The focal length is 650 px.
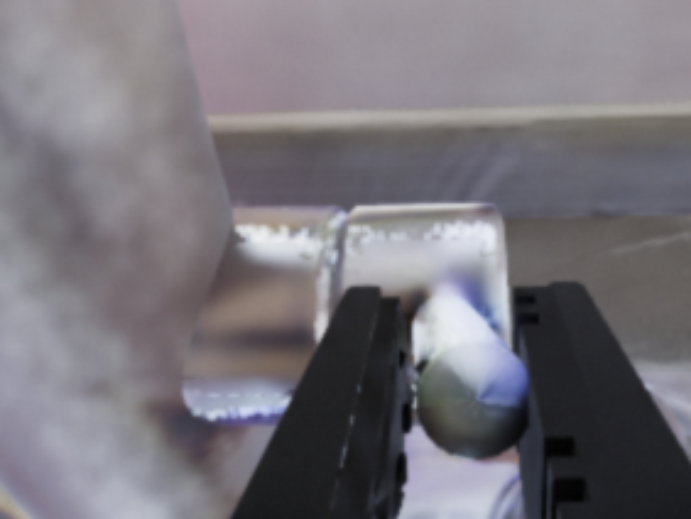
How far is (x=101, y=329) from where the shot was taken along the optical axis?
9.2cm

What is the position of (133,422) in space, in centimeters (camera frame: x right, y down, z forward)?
(-3.1, 2.4, 10.5)

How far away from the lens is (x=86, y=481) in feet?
0.363

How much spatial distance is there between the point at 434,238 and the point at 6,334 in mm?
59

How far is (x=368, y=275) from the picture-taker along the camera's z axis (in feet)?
0.329

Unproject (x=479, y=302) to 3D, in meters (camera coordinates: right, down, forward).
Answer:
(0.020, 0.006, 0.096)

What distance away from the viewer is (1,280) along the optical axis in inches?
3.17

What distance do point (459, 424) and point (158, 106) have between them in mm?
55

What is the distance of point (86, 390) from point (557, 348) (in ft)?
0.228

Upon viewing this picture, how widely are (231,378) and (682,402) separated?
0.117m

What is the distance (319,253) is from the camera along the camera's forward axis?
10.4 centimetres

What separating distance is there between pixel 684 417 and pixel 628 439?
13.4 centimetres

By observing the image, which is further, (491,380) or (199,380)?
(199,380)

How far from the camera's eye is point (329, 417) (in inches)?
1.92

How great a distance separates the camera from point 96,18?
0.234ft

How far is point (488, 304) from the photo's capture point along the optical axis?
0.314ft

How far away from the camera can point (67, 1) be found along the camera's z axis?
68 millimetres

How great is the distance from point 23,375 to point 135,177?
1.22 inches

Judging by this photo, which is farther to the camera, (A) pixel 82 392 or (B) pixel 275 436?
(A) pixel 82 392

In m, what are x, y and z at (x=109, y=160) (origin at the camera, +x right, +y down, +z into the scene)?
(-0.027, -0.012, 0.079)
